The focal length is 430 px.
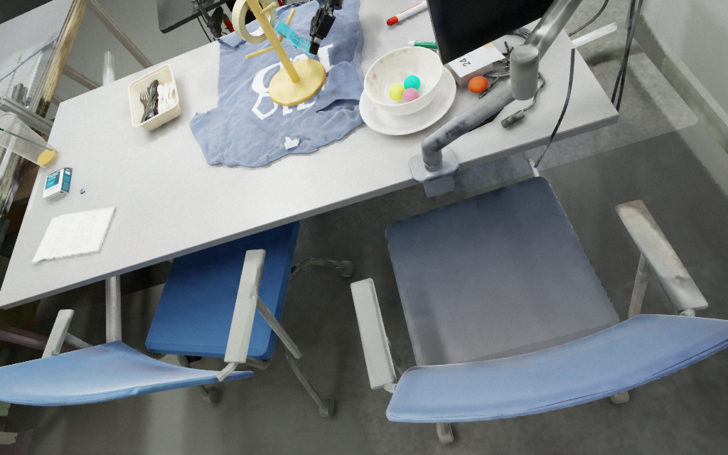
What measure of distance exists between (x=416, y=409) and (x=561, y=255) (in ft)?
2.08

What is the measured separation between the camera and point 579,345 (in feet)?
2.61

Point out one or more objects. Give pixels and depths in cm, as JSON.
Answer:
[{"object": "white napkin", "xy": [92, 225], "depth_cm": 113.4}, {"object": "chair", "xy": [217, 318], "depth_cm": 123.1}, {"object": "beige tray", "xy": [168, 77], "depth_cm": 134.0}, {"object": "coiled dark cable", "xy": [504, 70], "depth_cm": 96.3}, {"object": "wooden rack", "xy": [284, 89], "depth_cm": 114.8}]

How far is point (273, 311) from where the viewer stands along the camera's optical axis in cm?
119.4

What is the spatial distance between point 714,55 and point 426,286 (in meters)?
1.18

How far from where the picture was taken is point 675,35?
1.49 meters

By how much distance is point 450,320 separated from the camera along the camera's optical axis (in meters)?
1.03

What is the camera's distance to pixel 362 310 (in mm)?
889

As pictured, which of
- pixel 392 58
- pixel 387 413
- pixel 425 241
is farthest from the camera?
pixel 425 241

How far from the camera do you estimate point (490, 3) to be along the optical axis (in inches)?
29.18

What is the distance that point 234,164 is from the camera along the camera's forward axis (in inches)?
42.51

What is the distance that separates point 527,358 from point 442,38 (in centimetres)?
61.0

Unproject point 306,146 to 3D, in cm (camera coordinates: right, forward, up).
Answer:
(-13.8, 103.3, 19.4)

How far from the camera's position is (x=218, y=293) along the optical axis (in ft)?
4.17

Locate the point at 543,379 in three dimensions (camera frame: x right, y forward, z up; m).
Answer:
(0.257, 0.616, -0.219)

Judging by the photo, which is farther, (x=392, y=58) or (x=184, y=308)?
(x=184, y=308)

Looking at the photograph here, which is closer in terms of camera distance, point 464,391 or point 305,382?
point 464,391

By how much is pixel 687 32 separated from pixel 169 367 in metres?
1.88
